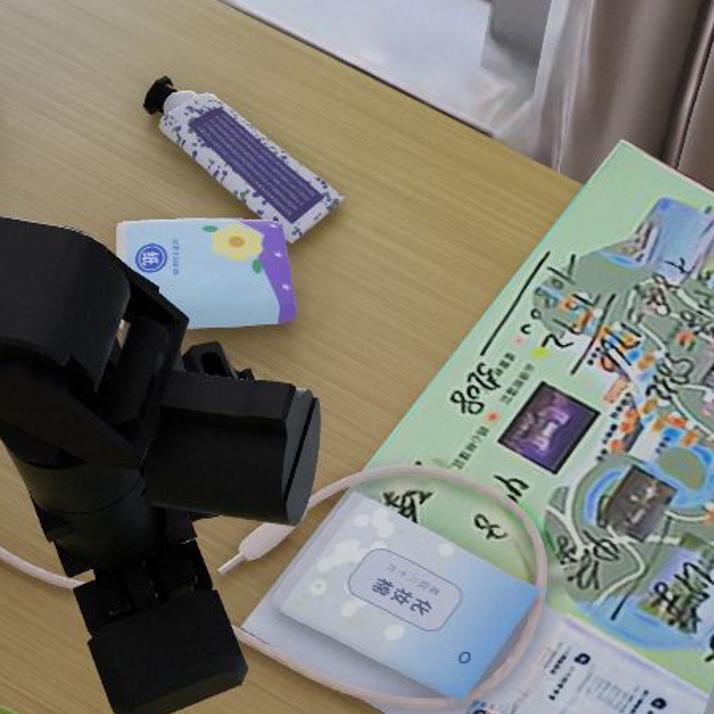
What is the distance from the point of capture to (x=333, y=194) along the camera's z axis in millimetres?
1745

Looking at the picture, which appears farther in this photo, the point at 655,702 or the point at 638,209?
the point at 638,209

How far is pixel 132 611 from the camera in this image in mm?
1306

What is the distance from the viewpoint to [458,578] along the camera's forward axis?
1587mm

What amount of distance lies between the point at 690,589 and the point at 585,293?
20.6 cm

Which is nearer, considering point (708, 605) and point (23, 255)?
point (23, 255)

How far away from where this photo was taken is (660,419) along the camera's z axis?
1676mm

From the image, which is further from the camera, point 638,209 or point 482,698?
point 638,209

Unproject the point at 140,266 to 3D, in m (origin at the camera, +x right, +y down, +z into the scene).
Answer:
(-0.123, -0.052, 1.673)

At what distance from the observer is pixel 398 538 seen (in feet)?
5.25

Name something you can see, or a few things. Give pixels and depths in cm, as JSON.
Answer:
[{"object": "cotton pad pack", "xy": [396, 614], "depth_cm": 157.0}, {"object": "pink charging cable", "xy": [539, 547], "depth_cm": 161.0}, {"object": "white purple tube", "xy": [285, 188], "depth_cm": 173.9}]

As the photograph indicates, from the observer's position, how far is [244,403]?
118.9cm

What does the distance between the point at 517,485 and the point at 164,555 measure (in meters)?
0.38

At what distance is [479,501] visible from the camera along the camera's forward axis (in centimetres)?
163.4

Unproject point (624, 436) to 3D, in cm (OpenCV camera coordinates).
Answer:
(15.1, 4.5, 166.7)

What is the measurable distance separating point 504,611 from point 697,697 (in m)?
0.11

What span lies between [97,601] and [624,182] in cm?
57.3

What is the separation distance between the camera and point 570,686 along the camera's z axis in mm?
1570
